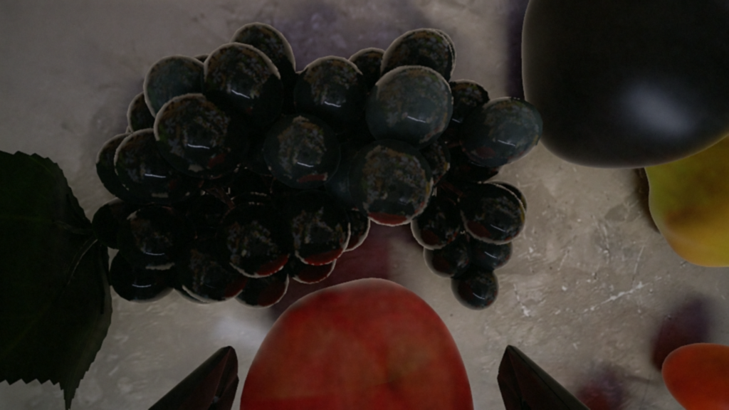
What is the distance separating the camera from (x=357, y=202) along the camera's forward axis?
60 mm

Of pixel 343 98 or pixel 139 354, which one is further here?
pixel 139 354

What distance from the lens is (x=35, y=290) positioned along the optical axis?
65mm

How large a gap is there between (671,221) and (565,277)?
4.6 cm

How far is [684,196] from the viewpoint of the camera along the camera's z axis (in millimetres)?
110

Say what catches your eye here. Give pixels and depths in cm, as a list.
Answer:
- black fake grapes (247, 243): 6.8 cm

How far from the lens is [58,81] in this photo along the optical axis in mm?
105

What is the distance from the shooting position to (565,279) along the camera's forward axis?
137mm

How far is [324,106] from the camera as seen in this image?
0.224ft

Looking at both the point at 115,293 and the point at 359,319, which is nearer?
the point at 359,319

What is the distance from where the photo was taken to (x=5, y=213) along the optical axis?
6.4cm

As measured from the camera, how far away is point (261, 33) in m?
0.072

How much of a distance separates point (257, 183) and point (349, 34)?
2.88 inches

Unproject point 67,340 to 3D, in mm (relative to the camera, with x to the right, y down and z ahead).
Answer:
(-78, 36, 71)

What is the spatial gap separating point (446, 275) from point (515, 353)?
1.37 inches

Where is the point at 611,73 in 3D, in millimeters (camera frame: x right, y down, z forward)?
(72, -38, 79)

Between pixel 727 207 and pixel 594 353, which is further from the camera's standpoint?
pixel 594 353

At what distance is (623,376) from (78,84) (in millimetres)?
290
